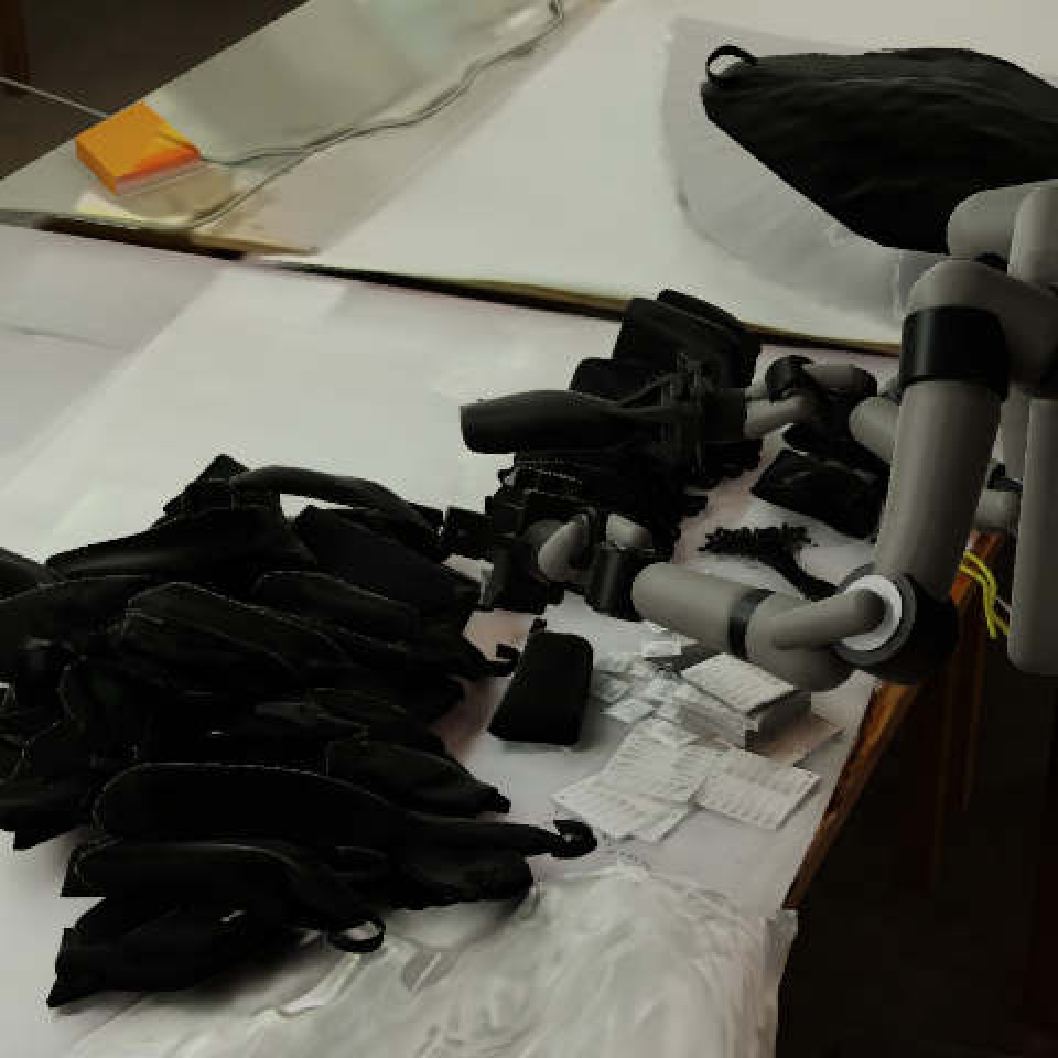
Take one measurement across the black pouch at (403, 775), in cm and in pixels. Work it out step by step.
Actual span ~ 15.4 cm
Opposite edges: (328, 751), (491, 805)
Span in the image = sqrt((491 - 328)**2 + (805 - 751)**2) = 172 px
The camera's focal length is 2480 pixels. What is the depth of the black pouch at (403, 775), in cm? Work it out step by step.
Depth = focal length * actual span / span in the image = 2480 * 15.4 / 172 = 222.0 cm
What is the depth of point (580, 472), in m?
2.725
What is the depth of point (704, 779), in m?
2.329
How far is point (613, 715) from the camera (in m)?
2.442
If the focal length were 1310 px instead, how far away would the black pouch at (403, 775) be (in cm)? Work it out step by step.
Depth = focal length * actual span / span in the image = 1310 * 15.4 / 172 = 117.3 cm
